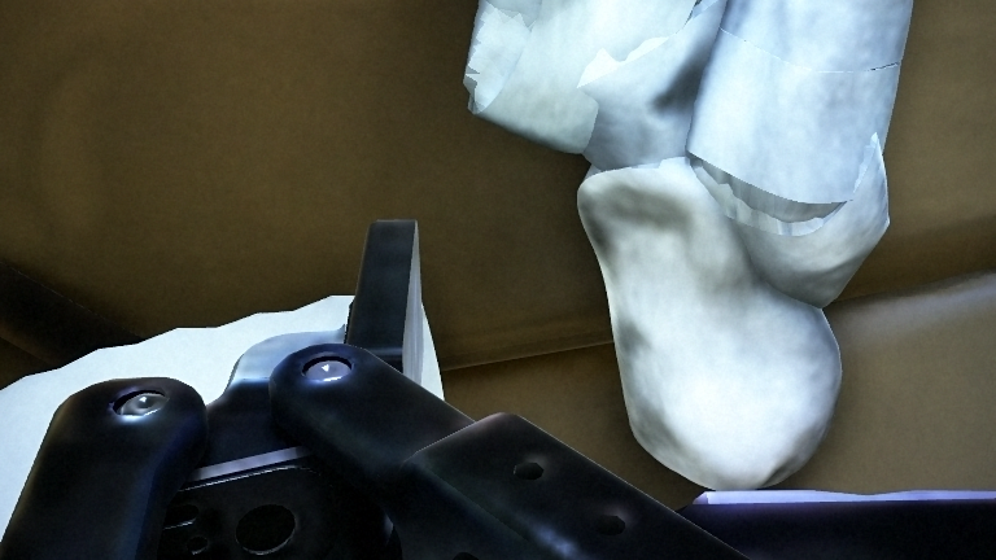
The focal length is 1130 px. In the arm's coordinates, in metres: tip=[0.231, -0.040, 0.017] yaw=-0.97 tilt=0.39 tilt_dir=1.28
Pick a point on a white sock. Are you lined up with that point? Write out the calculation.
White sock: at (700, 370)
Spot straight below the gripper: (735, 182)
Error right in the image ≈ -0.008 m
Error up in the image ≈ -0.049 m
Image right, in the arm's axes = (cos(yaw), sin(yaw)) = (cos(-0.97), sin(-0.97)) = (0.565, -0.825)
Image up, in the arm's axes = (-sin(yaw), cos(yaw)) = (0.825, 0.565)
Move = error right × image right + error up × image up = -0.008 × (0.565, -0.825) + (-0.049) × (0.825, 0.565) = (-0.045, -0.021) m
Target = tip + move = (0.231, -0.040) + (-0.045, -0.021) = (0.186, -0.061) m
Distance to move = √((-0.045)² + (-0.021)²) = 0.050 m
Lined up (within 0.02 m)? 0.050 ≥ 0.02, so no
